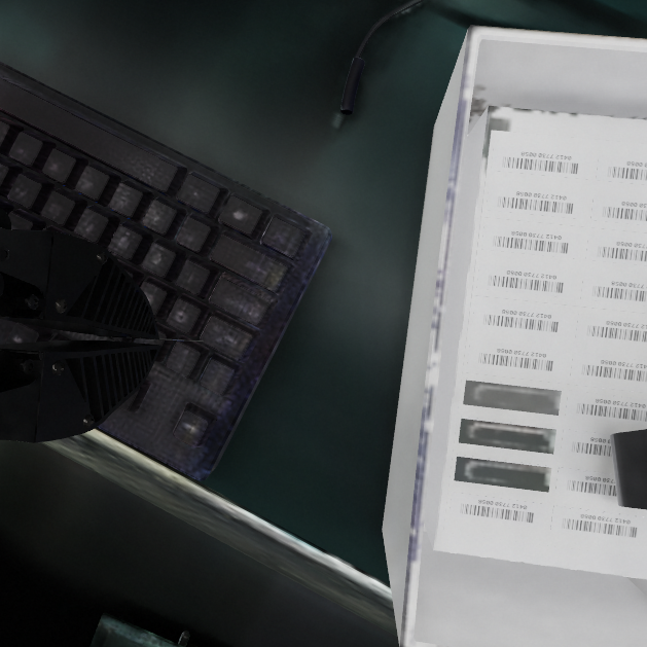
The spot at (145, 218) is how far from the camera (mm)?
It's about 237 mm away.
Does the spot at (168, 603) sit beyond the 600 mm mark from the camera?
no
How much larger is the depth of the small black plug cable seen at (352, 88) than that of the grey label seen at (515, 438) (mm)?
43 mm more distance.
